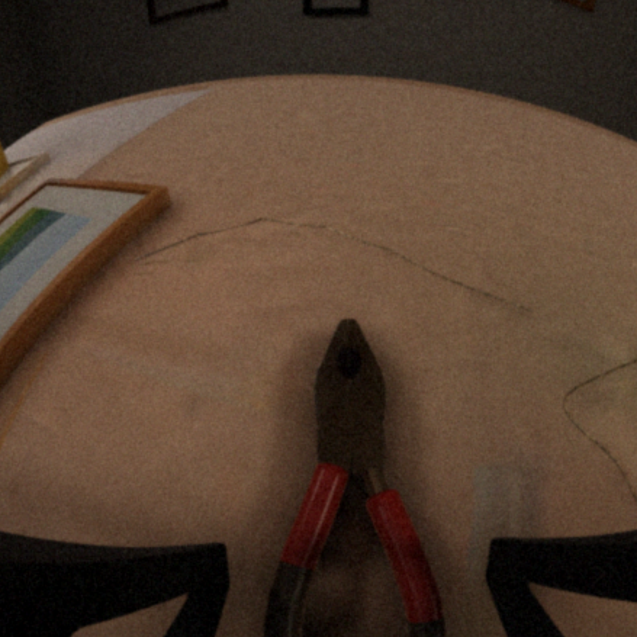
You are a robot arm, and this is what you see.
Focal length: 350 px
Question: My hand camera: how far up or down to the spot at pixel (35, 229) from my aim (m)? Round it. Tell me briefly.
Answer: That's 0.15 metres up, gripper frame.

Question: My hand camera: how far up or down to the spot at pixel (87, 209) from my aim (m)? Round it. Tell me briefly.
Answer: That's 0.16 metres up, gripper frame.

Question: What is the depth value of the spot at pixel (35, 229) (m)? Round it. Tell me briefly.
Answer: Looks like 0.19 metres.

Question: The spot at pixel (35, 229) is to the right of the end effector, true? Return a boolean.
Answer: false

Question: In this wrist-cam shot, is the spot at pixel (87, 209) on the left or the right side of the fingers? Tell me briefly.
Answer: That's left.

Question: how far till the fingertips are even with the spot at pixel (87, 209)
[m] Round it. Tell me briefly.
Answer: 0.10 metres ahead.

